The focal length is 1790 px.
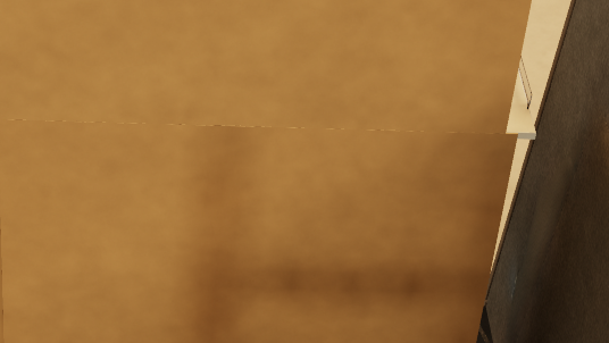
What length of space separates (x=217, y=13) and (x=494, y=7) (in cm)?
31.0

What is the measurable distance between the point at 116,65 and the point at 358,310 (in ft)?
1.610

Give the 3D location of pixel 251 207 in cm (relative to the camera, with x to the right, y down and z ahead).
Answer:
(-6.4, 4.3, 217.5)

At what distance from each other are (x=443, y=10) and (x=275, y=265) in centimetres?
42.2

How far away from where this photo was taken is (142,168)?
2127 mm

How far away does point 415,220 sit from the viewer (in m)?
2.205

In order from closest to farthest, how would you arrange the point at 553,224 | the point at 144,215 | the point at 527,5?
the point at 527,5
the point at 144,215
the point at 553,224

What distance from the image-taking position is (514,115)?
7.071 feet

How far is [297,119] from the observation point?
209.4 centimetres

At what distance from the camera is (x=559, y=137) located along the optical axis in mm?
2533

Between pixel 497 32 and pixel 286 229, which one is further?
pixel 286 229

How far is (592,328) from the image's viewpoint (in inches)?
91.33

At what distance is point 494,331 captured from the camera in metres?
2.801

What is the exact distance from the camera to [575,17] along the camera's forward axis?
2502 millimetres

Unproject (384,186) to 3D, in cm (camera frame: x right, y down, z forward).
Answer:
(9.6, 1.8, 216.7)

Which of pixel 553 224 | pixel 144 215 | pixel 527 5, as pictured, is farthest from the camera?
pixel 553 224

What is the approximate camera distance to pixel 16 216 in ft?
7.094

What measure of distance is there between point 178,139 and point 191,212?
11.6 cm

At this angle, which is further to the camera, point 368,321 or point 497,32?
point 368,321

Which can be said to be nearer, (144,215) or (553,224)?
(144,215)

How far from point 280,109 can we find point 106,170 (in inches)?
8.80

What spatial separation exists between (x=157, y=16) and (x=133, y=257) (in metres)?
0.363

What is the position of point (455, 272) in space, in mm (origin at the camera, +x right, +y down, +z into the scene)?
(189, 126, 2264)
